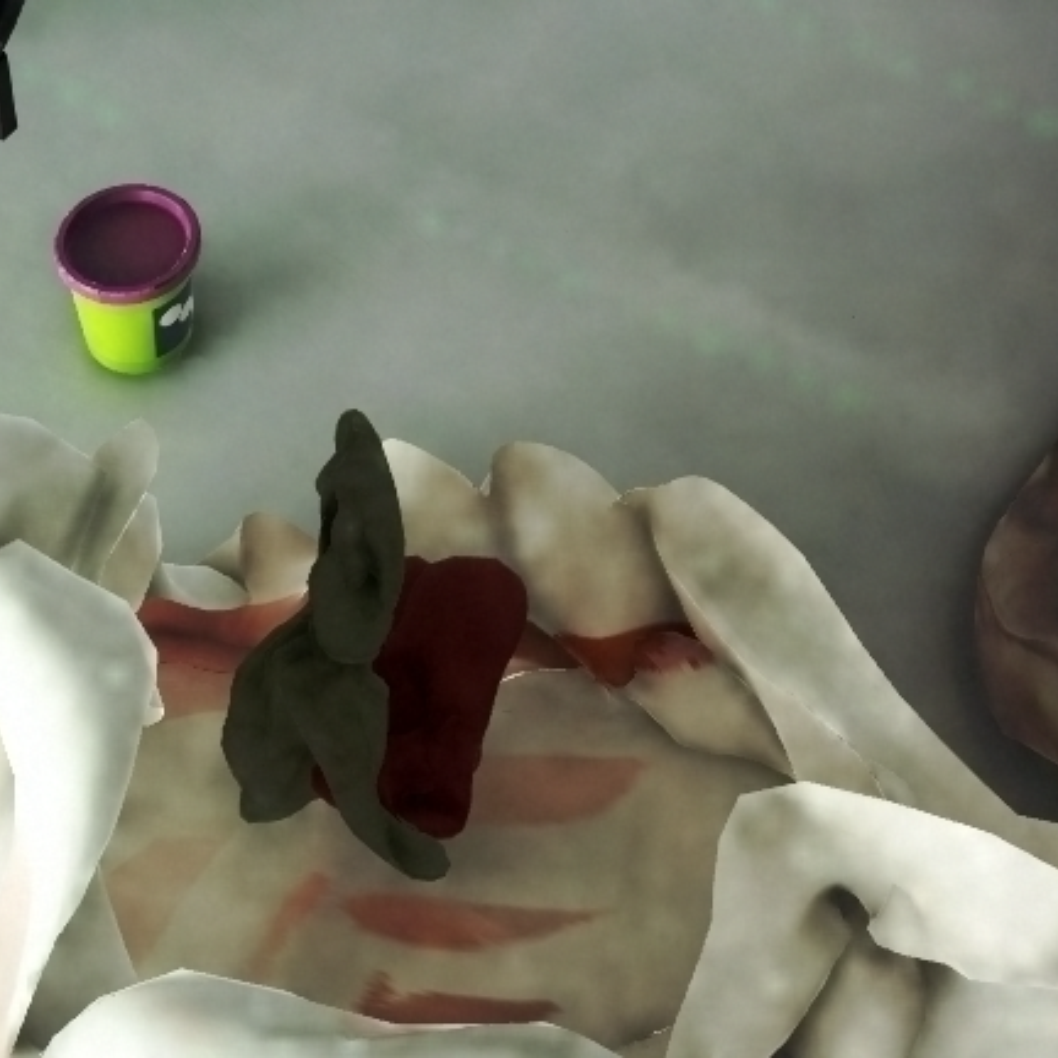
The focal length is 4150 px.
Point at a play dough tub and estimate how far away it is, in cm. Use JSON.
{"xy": [157, 319], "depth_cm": 139.3}
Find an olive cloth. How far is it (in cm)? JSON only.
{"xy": [339, 699], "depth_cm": 121.3}
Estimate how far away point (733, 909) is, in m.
1.155
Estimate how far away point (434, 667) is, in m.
1.245
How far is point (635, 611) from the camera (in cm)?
130.2
